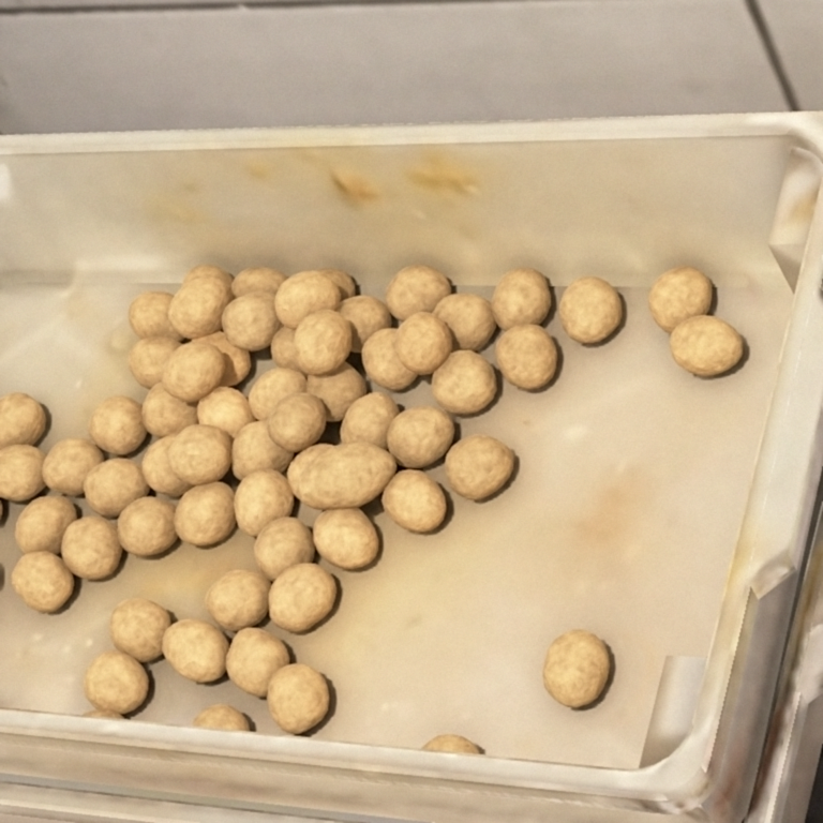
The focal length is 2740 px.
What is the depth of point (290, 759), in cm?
105.1
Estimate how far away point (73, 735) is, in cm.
109.7
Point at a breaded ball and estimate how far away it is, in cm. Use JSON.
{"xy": [589, 310], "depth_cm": 120.8}
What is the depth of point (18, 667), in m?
1.255
